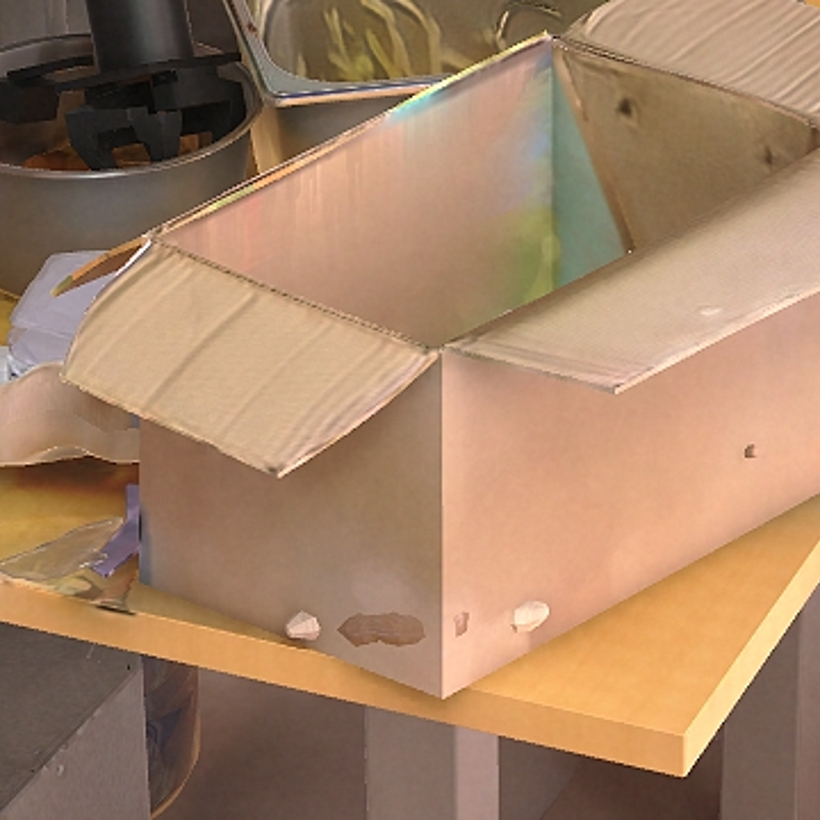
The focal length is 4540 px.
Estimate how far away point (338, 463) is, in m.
2.212
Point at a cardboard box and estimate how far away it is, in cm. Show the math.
Location: (306, 306)
Edge pixels: (394, 107), (641, 589)
Apparent size = √((641 - 394)² + (589 - 107)²) = 542 px
Physical size ≈ 28.3 cm
Distance = focal length × physical size / apparent size = 4540 × 28.3 / 542 = 237.1 cm
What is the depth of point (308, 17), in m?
2.757
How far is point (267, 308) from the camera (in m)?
2.184
